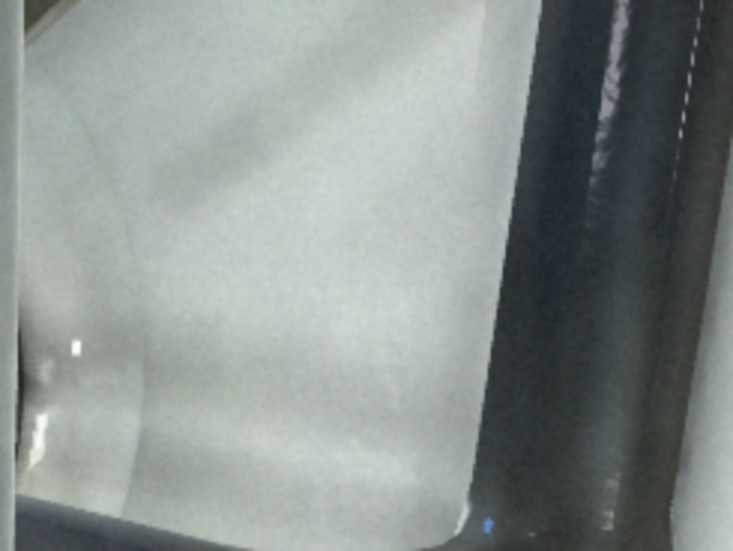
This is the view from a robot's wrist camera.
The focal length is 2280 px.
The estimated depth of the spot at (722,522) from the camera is two hundred thirty-seven millimetres.
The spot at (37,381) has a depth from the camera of two hundred ninety millimetres.
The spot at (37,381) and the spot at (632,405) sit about ninety-one millimetres from each other.
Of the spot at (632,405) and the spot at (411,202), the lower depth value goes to the spot at (632,405).
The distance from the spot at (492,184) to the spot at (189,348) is forty-six millimetres.
